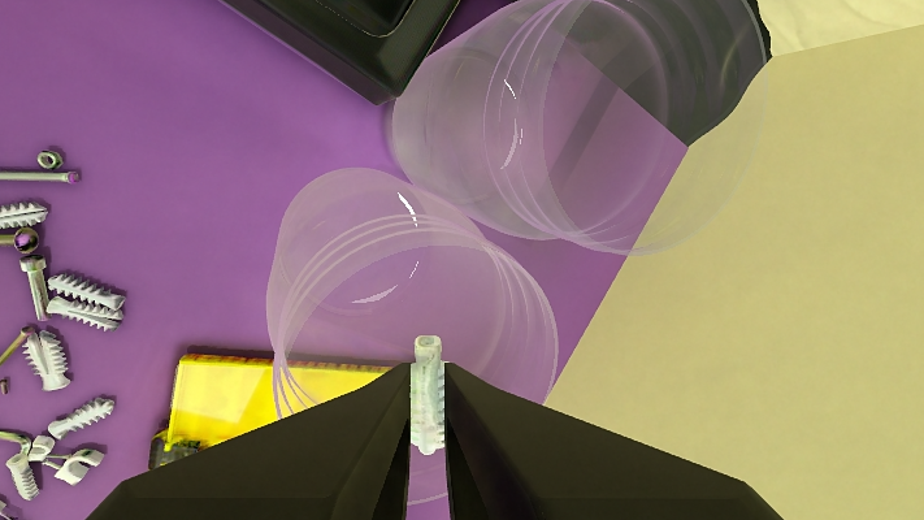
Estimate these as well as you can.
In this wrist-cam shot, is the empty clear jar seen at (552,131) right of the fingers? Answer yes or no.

yes

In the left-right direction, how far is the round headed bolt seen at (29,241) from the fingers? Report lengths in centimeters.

18.9 centimeters left

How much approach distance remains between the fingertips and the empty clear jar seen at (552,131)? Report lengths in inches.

around 5.3 inches

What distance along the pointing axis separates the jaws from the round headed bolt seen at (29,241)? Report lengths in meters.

around 0.083 meters

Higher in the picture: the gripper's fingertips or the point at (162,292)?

the point at (162,292)

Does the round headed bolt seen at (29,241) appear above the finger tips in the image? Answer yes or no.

yes

